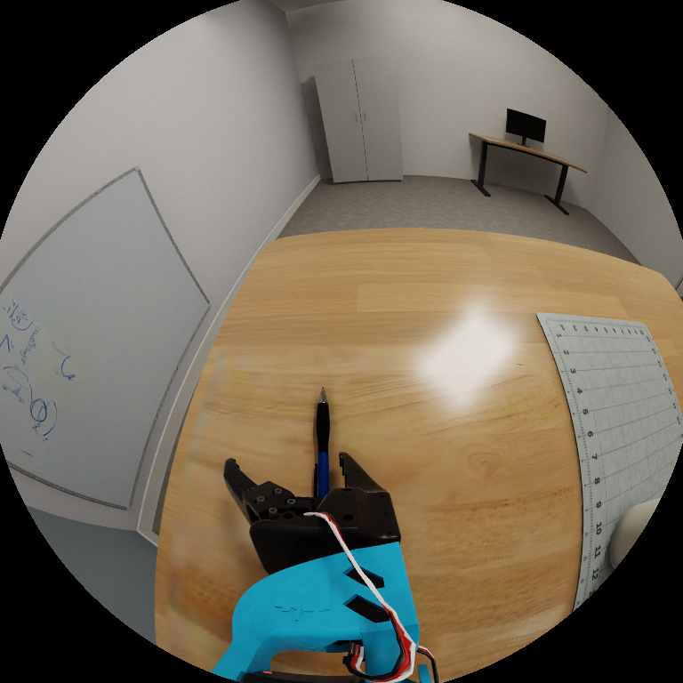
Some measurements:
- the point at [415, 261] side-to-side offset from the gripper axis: 5 inches to the right
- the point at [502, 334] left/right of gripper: right
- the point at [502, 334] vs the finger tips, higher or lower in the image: higher
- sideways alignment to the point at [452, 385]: 5 inches to the right
